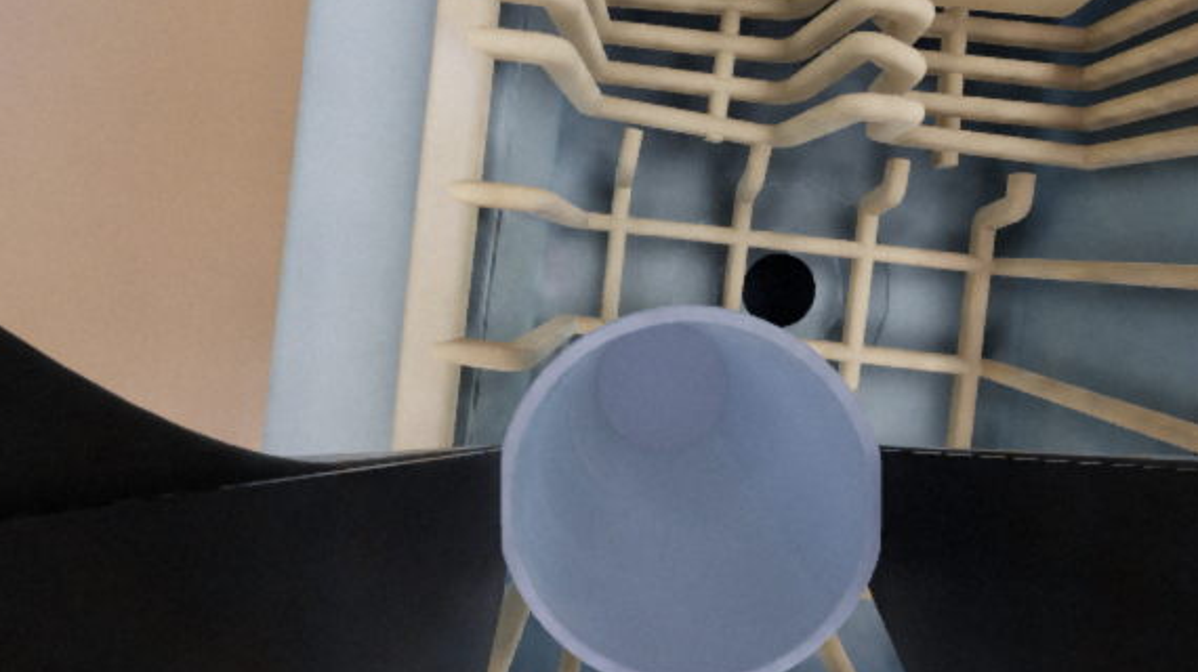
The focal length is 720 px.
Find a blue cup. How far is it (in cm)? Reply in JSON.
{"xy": [700, 435], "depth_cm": 15.6}
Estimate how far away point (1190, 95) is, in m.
0.117
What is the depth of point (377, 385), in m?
0.114
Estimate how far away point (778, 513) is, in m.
0.113
